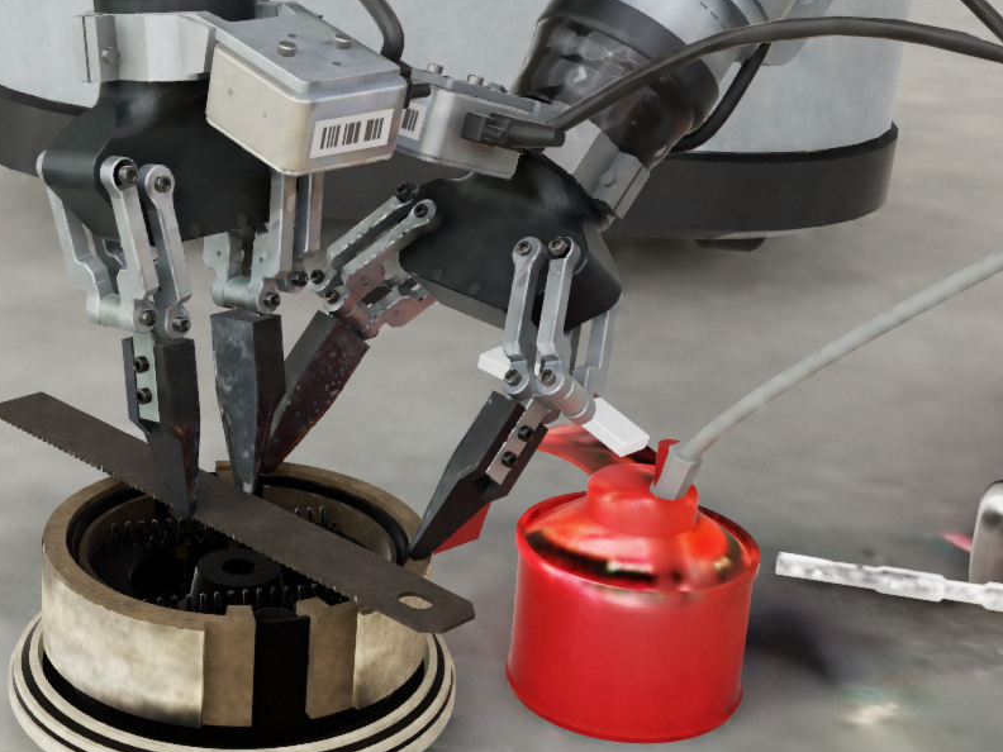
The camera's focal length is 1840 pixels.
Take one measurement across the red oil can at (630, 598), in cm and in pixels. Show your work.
Actual size ≈ 10.9 cm
Opposite edges: (611, 741), (651, 448)
Apparent size = √((651 − 611)² + (741 − 448)²) = 296 px
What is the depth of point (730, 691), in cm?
64.9
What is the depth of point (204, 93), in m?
0.54
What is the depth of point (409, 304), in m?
0.67
